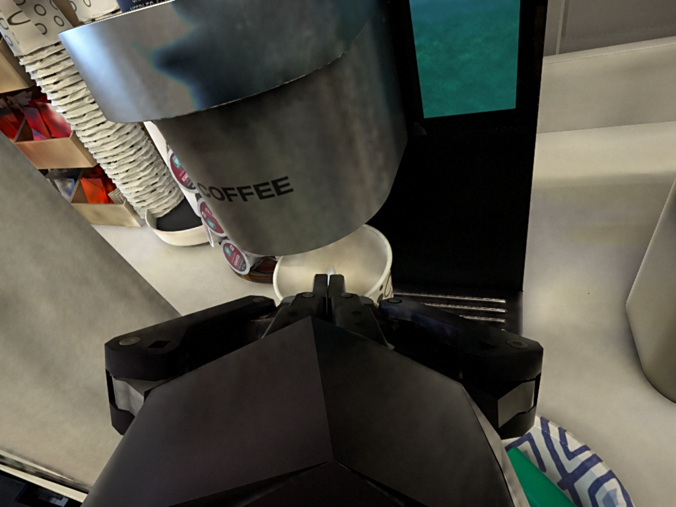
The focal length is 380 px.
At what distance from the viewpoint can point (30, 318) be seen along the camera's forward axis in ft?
0.69

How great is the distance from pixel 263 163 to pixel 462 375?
0.409ft

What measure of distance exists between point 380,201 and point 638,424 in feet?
0.88

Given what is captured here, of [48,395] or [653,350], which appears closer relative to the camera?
[48,395]

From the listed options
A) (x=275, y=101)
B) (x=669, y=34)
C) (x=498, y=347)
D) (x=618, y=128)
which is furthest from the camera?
(x=618, y=128)

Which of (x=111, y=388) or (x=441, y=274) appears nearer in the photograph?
(x=111, y=388)

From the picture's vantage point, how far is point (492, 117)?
0.25 metres

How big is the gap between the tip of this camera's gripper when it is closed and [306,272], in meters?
0.12

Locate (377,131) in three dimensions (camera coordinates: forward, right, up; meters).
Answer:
(0.211, 0.022, 0.067)

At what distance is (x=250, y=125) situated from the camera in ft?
0.54

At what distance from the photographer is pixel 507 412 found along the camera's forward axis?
10.3 centimetres

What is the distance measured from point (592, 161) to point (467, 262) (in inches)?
11.82

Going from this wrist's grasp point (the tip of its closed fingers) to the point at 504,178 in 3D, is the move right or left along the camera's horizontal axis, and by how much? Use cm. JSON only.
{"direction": "right", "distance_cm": 12.2}

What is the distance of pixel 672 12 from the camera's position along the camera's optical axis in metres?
0.46

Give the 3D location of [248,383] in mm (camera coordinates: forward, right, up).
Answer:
(54, -13, -18)

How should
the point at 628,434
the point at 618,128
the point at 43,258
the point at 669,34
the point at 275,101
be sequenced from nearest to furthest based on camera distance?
1. the point at 275,101
2. the point at 43,258
3. the point at 628,434
4. the point at 669,34
5. the point at 618,128

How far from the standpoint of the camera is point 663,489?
0.861ft

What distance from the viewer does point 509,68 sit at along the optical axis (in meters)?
0.22

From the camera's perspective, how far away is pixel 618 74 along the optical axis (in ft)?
1.64

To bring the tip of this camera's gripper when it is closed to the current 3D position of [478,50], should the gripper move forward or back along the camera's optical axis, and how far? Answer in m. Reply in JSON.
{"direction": "forward", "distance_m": 0.021}

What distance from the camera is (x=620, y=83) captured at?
505mm

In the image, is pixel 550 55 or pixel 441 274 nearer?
pixel 441 274

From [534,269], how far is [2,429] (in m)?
0.46

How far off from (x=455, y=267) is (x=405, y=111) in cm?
15.8

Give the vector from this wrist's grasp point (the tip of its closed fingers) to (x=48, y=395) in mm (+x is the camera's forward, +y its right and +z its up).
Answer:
(25, -164, -61)

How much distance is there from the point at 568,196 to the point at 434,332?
439 mm

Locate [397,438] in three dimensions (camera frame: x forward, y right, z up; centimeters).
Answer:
(4.2, 0.7, -2.0)
